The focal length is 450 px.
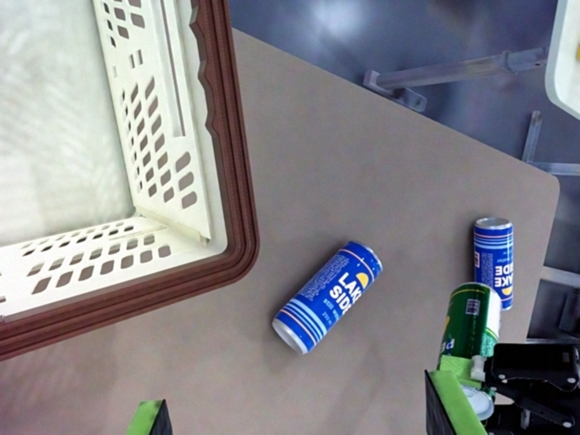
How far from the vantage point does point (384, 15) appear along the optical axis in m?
1.697

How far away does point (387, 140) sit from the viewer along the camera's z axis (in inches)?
22.30

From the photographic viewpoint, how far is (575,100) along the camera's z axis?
81.2 cm

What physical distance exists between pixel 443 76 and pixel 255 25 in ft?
2.004

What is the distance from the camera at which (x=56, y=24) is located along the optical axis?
1.136ft

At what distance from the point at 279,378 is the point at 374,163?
0.923ft

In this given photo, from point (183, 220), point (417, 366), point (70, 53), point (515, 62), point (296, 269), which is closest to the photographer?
point (183, 220)

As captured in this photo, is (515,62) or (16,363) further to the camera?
(515,62)

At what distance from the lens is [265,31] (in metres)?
1.434

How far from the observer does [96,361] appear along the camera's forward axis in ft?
1.327

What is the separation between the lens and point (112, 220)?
0.388 metres

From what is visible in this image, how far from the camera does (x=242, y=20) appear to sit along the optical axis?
1.385m

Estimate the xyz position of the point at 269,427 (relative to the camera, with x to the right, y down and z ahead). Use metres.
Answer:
(-0.023, 0.245, 0.525)

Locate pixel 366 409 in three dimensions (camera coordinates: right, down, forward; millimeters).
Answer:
(105, 262, 614)

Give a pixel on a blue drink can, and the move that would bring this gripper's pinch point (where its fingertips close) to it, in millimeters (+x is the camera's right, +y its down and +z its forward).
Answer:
[489,268], offset (295, 15, 515)

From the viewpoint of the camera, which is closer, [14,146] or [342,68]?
[14,146]

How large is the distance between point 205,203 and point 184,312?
22.6 centimetres

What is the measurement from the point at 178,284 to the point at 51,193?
0.672 feet

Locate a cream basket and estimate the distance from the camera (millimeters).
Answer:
(49, 200), 360 millimeters
